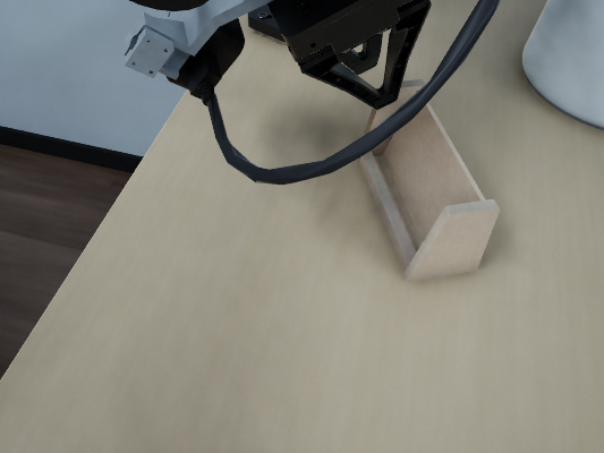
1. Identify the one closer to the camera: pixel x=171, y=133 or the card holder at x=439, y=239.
the card holder at x=439, y=239
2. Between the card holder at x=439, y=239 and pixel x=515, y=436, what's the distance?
0.10m
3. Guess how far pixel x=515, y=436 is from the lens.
0.25m
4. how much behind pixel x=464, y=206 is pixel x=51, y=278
0.88m
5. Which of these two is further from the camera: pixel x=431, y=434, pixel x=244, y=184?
pixel x=244, y=184
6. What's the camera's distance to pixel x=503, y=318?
0.29m
